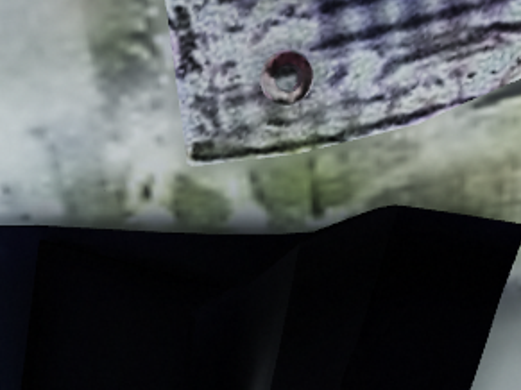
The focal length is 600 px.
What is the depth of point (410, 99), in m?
0.154
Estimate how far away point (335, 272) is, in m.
0.141
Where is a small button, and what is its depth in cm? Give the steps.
Location: (296, 72)
Opposite edges: (286, 48), (286, 105)
Apparent span = 105 − 48 = 57 px
Real span ≈ 1.3 cm
Distance = focal length × real span ÷ apparent span = 600 × 1.3 ÷ 57 = 13.7 cm
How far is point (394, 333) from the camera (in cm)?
16.3
